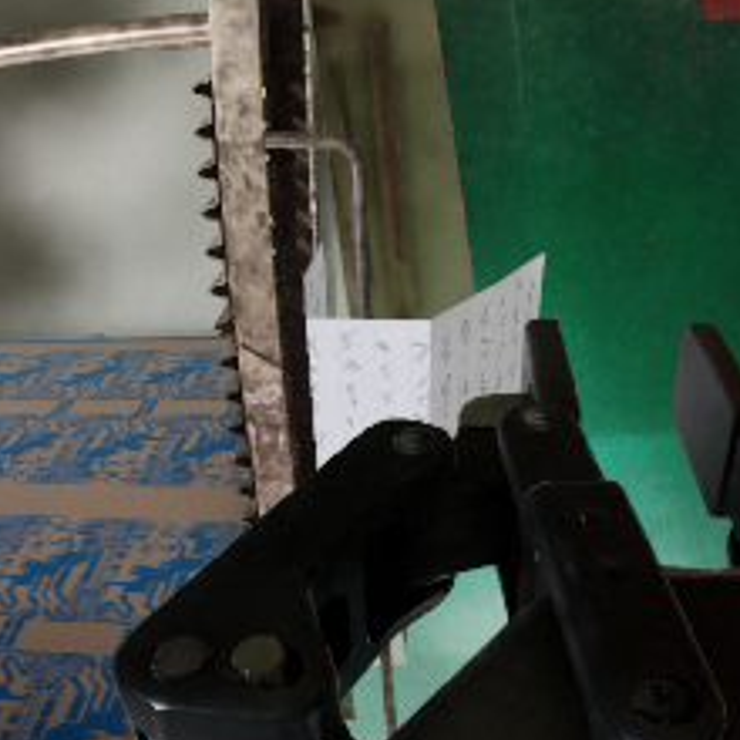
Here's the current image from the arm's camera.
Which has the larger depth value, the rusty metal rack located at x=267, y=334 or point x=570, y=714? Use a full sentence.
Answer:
In this photo, of the rusty metal rack located at x=267, y=334 and point x=570, y=714, the more distant one is the rusty metal rack located at x=267, y=334.
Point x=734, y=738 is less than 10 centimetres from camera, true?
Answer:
Yes.
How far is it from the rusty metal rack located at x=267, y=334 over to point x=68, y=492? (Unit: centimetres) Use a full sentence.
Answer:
Measured point to point, the rusty metal rack located at x=267, y=334 and point x=68, y=492 are 15.5 centimetres apart.
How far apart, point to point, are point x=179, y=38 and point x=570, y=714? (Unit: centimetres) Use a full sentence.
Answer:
Point x=179, y=38 and point x=570, y=714 sit about 27.7 centimetres from each other.
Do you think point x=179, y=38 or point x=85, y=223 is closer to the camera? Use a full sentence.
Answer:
Of point x=179, y=38 and point x=85, y=223, the one in front from the camera's view is point x=179, y=38.
